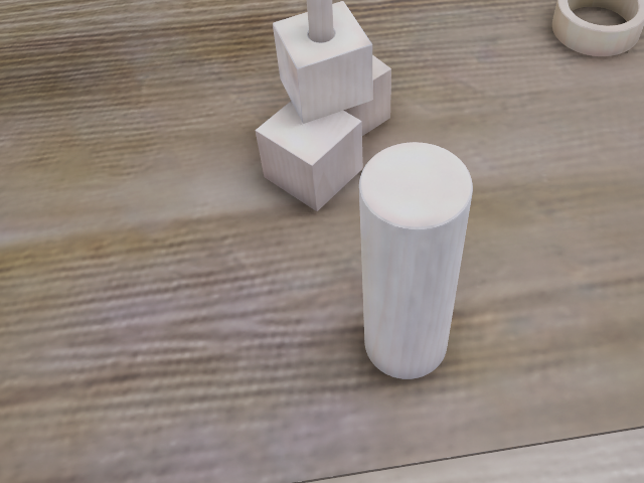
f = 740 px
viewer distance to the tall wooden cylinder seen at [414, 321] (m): 0.225
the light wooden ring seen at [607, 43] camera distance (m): 0.339
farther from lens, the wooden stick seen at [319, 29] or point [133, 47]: point [133, 47]
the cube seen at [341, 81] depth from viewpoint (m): 0.282
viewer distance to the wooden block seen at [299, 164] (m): 0.286
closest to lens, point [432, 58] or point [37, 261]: point [37, 261]
